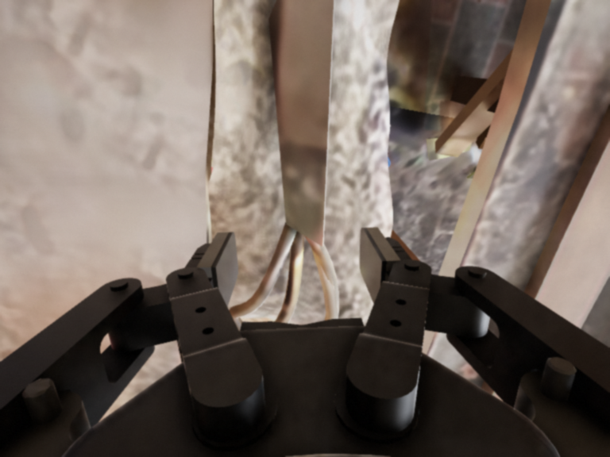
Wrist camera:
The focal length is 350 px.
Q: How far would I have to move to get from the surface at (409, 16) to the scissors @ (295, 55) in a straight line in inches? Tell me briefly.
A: Somewhere around 31.6 inches.
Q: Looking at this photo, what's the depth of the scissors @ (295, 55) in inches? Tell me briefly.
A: 6.9 inches from the camera.
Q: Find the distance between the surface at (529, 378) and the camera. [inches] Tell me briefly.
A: It's about 3.0 inches away.
